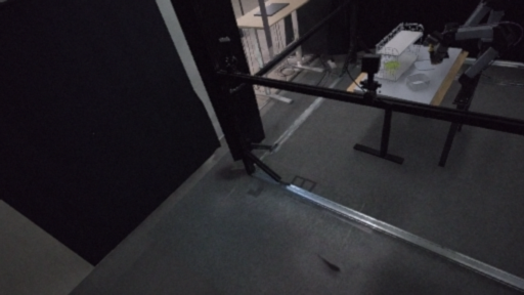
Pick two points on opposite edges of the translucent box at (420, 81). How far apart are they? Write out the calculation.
Physical span: about 15.5 cm
Endpoints: (406, 85), (430, 79)
Span in the image = sqrt((430 - 406)^2 + (85 - 79)^2) = 25 px
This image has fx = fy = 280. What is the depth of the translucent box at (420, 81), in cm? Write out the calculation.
Depth = focal length * physical span / span in the image = 280 * 15.5 / 25 = 173.6 cm
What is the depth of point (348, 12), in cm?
317.2
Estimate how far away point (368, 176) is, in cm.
219.6
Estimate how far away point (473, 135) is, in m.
2.275
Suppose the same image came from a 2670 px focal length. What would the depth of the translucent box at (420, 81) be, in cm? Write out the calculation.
Depth = focal length * physical span / span in the image = 2670 * 15.5 / 25 = 1655.4 cm
